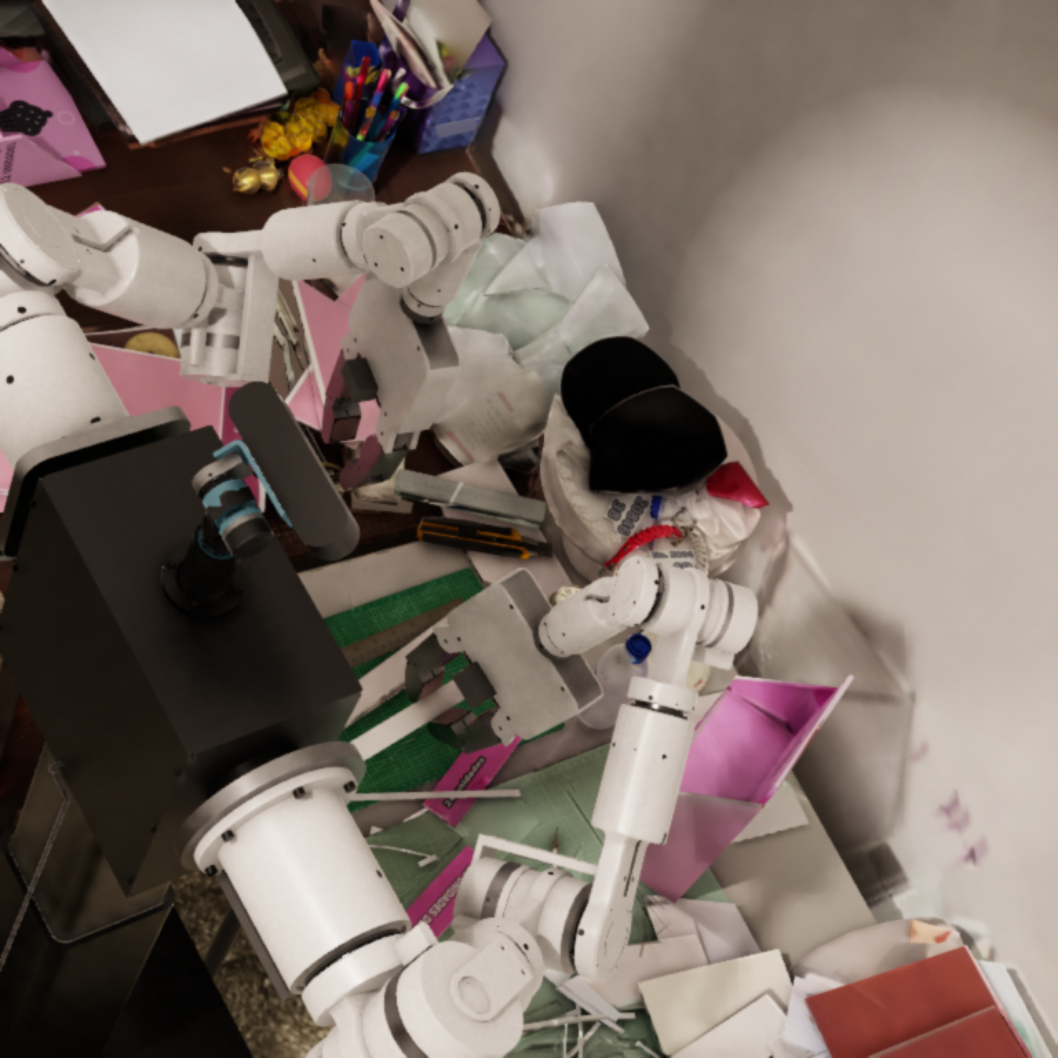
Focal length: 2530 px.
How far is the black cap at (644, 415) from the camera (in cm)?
288.3
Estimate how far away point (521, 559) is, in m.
2.974
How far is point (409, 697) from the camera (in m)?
2.748
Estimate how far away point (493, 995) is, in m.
2.029
